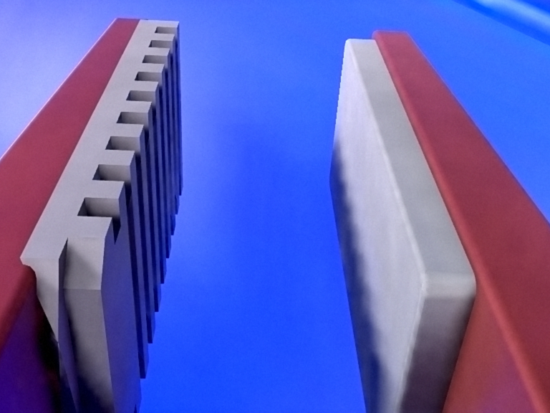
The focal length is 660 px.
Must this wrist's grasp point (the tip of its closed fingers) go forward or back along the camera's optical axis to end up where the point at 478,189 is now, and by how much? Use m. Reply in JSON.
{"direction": "back", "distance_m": 0.031}

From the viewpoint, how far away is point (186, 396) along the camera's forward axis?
13.8 centimetres

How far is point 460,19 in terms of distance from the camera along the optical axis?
0.137 meters

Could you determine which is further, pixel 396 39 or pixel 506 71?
pixel 506 71

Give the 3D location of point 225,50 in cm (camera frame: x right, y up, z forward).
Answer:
(-1.1, 3.6, 15.0)

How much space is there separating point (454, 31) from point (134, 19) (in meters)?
0.087

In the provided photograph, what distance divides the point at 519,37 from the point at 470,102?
16mm

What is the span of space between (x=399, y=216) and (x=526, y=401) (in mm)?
15

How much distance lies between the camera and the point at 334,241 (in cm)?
13.5

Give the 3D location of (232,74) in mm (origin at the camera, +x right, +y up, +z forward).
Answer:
(-10, 30, 149)

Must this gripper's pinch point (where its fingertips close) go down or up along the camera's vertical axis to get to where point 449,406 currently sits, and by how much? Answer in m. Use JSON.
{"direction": "down", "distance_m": 0.023}

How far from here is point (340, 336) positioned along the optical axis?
0.132 m

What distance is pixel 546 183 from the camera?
126mm

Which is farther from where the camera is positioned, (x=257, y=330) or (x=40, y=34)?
(x=40, y=34)

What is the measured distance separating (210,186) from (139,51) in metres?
0.086

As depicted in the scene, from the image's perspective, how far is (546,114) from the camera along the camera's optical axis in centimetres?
12.9

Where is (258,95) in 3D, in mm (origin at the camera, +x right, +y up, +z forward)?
(-4, 25, 146)

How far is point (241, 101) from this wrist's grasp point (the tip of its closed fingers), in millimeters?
74

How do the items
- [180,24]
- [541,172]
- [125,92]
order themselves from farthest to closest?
[180,24] > [541,172] > [125,92]

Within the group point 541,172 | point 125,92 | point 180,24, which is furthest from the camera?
point 180,24

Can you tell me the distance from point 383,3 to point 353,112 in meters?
0.088

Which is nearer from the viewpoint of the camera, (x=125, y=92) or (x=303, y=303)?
(x=125, y=92)

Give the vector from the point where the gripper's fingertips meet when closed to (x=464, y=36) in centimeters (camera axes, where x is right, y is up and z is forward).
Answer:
(4.1, 2.4, 6.2)

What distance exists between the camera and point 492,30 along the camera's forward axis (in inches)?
5.29

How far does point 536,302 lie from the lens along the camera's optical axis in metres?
0.034

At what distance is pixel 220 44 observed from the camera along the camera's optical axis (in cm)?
15.1

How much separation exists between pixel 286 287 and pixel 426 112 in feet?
0.287
